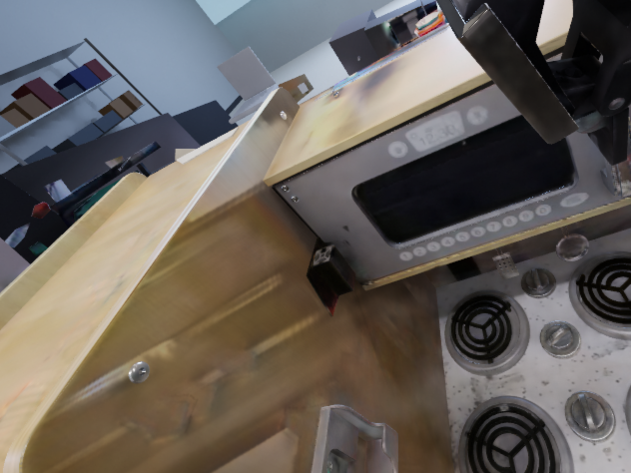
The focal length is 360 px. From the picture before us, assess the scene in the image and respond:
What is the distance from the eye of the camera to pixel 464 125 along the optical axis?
261mm

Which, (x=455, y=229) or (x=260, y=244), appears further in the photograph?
(x=455, y=229)

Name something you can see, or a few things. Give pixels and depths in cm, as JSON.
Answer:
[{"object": "hob knob", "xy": [582, 412], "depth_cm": 40.1}]

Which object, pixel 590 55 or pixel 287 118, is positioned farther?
pixel 287 118

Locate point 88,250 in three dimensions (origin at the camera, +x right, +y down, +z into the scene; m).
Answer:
(-0.234, 0.008, 0.452)

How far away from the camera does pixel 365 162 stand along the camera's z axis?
306 millimetres

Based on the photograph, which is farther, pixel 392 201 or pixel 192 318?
pixel 392 201

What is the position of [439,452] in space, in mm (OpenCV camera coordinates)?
(159, 260, 460)

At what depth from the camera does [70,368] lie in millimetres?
200

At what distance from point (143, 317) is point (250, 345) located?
0.077m

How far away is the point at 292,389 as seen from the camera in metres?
0.294

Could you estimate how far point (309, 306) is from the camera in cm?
34.0

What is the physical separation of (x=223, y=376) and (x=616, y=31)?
261 mm

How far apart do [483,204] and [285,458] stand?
25.7 cm

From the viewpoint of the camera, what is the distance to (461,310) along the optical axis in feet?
1.905

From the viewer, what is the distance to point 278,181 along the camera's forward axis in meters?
0.338

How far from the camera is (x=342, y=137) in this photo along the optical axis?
29.9cm

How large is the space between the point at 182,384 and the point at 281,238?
139 millimetres
